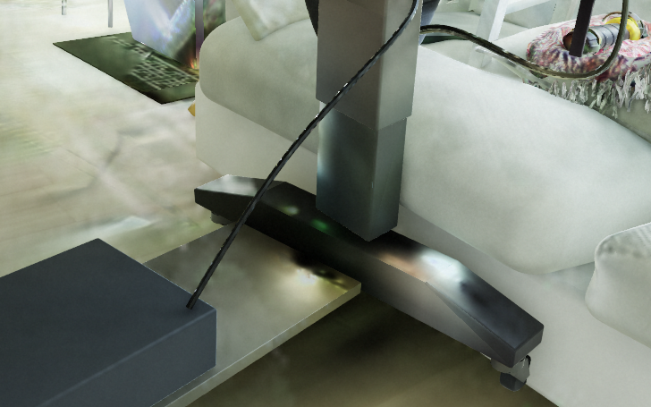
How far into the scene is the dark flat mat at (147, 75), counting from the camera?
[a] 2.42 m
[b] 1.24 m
[a] 2.42 m
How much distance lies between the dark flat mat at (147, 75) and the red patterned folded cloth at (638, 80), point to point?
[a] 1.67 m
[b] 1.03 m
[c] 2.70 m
[a] 1.67 m
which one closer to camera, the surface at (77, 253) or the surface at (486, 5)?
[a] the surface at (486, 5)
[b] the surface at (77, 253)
[b] the surface at (77, 253)
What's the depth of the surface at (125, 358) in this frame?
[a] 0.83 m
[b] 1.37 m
[a] 0.83 m
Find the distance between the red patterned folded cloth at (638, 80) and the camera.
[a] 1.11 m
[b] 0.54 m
[a] 1.11 m
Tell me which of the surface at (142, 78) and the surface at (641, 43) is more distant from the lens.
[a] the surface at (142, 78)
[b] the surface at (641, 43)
[a] the surface at (142, 78)
